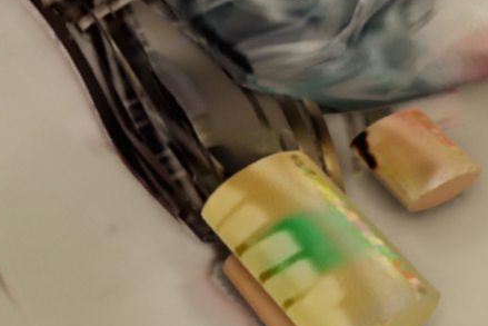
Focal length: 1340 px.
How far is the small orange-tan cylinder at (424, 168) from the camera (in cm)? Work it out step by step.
True size ≈ 9.5 cm
Opposite edges: (379, 120), (452, 197)
Size in pixels = √((452 - 379)² + (197 - 120)²) = 106 px
Depth = focal length × true size / size in pixels = 1340 × 9.5 / 106 = 120.1 cm
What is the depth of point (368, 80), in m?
1.272
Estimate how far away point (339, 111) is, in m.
1.272
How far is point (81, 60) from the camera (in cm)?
132.5
